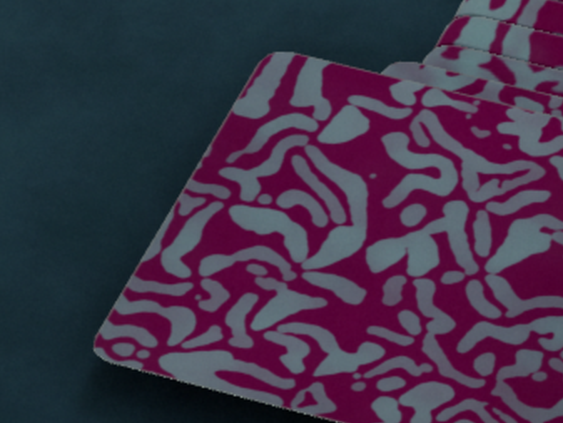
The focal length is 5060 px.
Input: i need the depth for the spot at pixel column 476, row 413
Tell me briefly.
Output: Maybe 0.572m.
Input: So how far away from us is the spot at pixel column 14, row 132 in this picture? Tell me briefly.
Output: Depth: 0.620m.
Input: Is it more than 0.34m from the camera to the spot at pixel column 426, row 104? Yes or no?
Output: Yes.
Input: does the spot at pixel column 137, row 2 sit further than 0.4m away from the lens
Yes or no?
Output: Yes.
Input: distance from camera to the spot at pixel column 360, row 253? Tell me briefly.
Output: That's 0.592m.
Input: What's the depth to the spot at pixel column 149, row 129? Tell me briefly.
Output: Around 0.620m.
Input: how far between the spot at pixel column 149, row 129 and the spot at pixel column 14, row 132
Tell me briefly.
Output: ~0.017m
